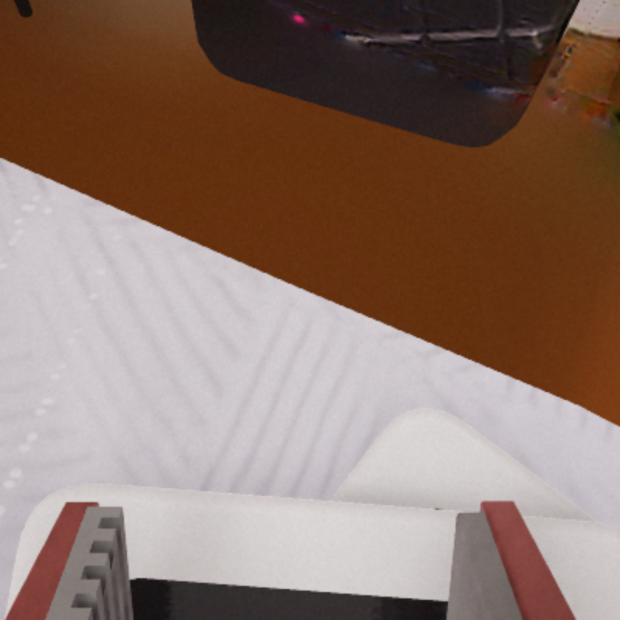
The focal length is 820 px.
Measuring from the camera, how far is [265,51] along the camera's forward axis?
796mm

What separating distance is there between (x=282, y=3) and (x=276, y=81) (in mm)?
116

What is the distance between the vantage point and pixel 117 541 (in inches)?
3.51

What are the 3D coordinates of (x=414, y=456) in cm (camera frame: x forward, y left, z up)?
(14.0, -1.8, -2.5)

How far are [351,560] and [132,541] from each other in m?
0.032

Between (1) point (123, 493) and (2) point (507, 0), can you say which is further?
(2) point (507, 0)

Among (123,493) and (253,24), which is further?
(253,24)

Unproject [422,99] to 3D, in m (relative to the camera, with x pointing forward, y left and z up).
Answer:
(0.796, -0.108, 0.202)

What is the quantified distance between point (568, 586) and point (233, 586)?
0.049 metres

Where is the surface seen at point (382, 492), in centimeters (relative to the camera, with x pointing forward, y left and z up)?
(13.8, -1.2, -3.0)

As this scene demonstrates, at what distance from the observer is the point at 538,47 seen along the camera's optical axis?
0.706 meters

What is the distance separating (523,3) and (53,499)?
0.637 metres

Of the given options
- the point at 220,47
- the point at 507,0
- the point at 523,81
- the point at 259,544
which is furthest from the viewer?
the point at 220,47

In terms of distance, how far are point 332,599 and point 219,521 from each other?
2.0 centimetres

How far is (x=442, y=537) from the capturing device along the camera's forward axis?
4.79 inches

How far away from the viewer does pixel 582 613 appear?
0.119 meters

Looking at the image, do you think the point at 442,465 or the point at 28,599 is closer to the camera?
the point at 28,599

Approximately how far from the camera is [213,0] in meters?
0.747

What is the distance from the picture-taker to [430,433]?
0.465 ft

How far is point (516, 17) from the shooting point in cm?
67.3

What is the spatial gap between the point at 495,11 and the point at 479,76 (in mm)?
80

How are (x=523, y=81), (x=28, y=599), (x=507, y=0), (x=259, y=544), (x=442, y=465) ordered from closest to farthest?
(x=28, y=599) → (x=259, y=544) → (x=442, y=465) → (x=507, y=0) → (x=523, y=81)

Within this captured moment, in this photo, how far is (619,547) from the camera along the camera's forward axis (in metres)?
0.123
